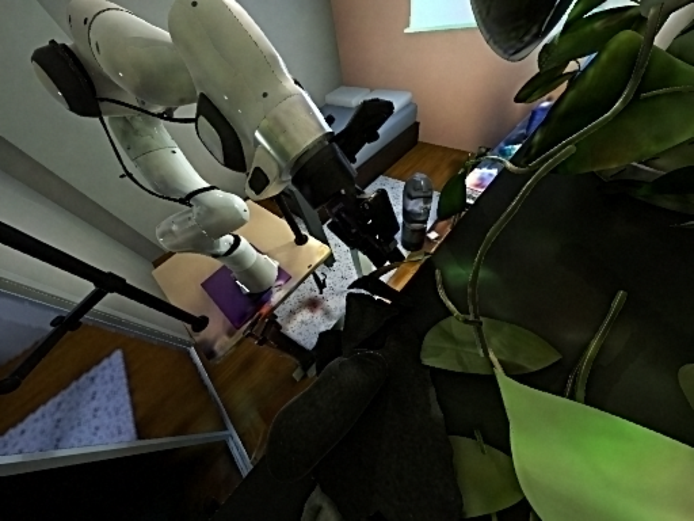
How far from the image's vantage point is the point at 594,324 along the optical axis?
189 mm

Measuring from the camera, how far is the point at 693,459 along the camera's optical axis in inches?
4.12

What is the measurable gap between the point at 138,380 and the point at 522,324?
1736mm

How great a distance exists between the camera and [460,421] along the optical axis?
16.8 cm

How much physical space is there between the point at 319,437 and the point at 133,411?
1.464 m

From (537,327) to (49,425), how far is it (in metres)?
1.411

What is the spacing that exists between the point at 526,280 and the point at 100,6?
26.87 inches

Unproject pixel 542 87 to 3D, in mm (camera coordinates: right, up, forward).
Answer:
(415, 367, 447)

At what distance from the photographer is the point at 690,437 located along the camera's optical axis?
5.60 inches

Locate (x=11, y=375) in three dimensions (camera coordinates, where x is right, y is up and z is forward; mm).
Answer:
(-724, -247, 455)

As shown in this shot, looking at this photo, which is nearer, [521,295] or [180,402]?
[521,295]

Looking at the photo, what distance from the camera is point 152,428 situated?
3.319ft

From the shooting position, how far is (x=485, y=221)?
0.275 meters

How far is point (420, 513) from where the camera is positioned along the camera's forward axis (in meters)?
0.133

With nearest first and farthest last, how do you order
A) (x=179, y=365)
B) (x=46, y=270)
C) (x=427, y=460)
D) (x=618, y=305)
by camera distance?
(x=427, y=460) < (x=618, y=305) < (x=46, y=270) < (x=179, y=365)

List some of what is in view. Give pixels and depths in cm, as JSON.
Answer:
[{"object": "green trailing plant", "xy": [586, 448], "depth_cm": 11.2}]

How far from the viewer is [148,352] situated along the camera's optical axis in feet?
4.585

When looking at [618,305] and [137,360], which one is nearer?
[618,305]
